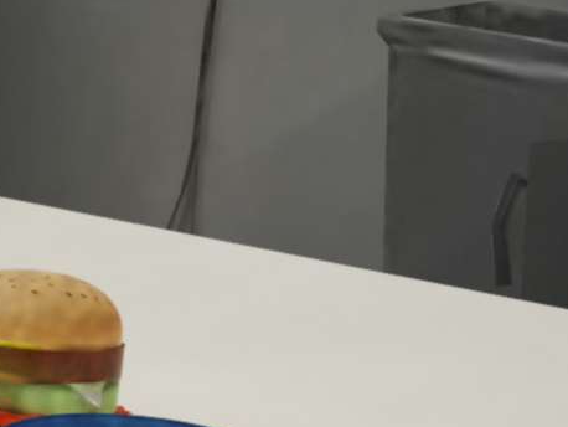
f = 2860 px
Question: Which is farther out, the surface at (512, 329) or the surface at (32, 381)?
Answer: Comparing the surface at (512, 329) with the surface at (32, 381), the object at greater depth is the surface at (512, 329).

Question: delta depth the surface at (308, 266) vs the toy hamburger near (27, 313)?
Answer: The surface at (308, 266) is more remote from the camera than the toy hamburger near (27, 313) by 0.449 metres.

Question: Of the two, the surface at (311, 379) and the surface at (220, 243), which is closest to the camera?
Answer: Weighing the surface at (311, 379) against the surface at (220, 243) for camera distance, the nearer is the surface at (311, 379).

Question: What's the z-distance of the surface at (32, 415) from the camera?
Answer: The distance between the lens and the surface at (32, 415) is 1.011 metres.

